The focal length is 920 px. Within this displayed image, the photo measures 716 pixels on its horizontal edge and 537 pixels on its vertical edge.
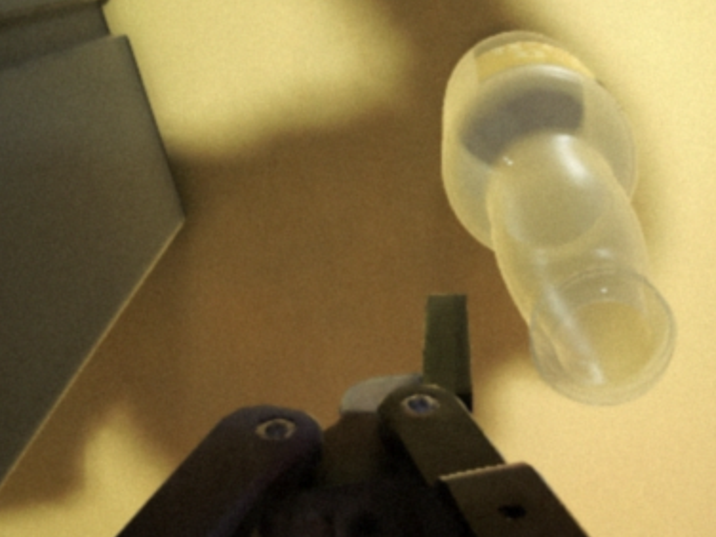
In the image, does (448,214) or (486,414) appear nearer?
(448,214)

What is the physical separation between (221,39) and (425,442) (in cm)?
30.6

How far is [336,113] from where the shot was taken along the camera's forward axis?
394 millimetres

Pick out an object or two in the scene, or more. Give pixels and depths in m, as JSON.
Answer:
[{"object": "glass bottle", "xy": [526, 130], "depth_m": 0.250}]

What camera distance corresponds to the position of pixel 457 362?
0.452 ft

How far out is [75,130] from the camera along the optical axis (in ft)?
1.046

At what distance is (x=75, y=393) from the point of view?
455 mm

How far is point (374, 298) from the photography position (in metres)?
0.423

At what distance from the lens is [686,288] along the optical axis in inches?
16.04

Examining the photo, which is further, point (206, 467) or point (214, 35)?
point (214, 35)

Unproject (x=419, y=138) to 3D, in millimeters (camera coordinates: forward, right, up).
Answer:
(394, 27, 56)

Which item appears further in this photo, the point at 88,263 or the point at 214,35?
the point at 214,35

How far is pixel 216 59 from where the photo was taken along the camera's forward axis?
15.39 inches

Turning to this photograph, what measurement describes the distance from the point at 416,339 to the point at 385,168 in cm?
8.3

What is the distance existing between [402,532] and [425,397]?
0.018m

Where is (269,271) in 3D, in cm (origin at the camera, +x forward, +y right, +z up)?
(42.3, -4.0, -0.1)

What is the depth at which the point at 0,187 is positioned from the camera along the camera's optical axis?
263 mm

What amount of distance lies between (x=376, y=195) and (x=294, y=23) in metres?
0.081
